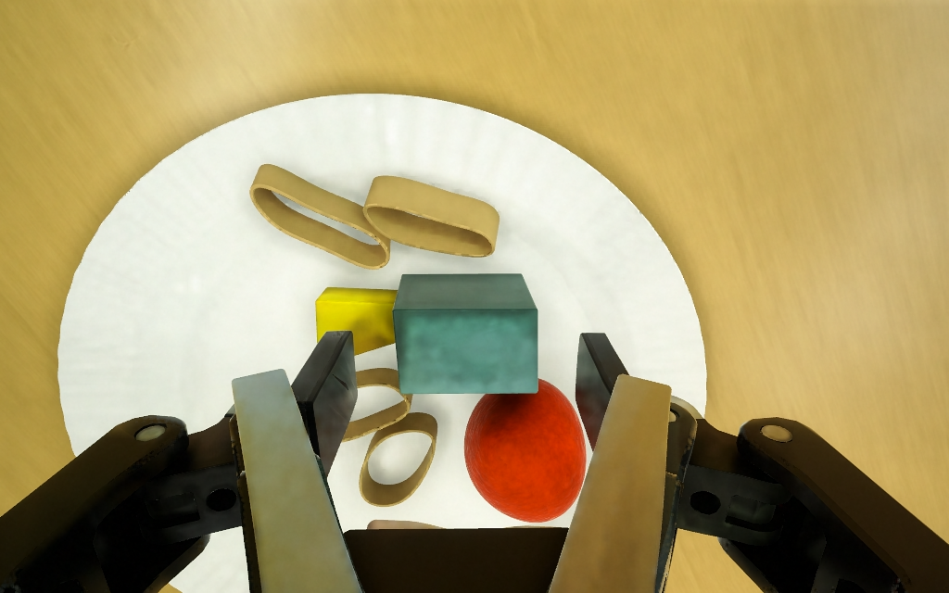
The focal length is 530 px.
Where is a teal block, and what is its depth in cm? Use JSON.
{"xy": [478, 331], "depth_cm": 15.2}
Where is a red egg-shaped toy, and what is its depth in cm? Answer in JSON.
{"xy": [527, 482], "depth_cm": 15.8}
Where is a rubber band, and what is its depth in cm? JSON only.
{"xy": [361, 258], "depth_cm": 17.1}
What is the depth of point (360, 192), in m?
0.168
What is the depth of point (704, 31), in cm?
15.7
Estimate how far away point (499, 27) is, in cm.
15.7
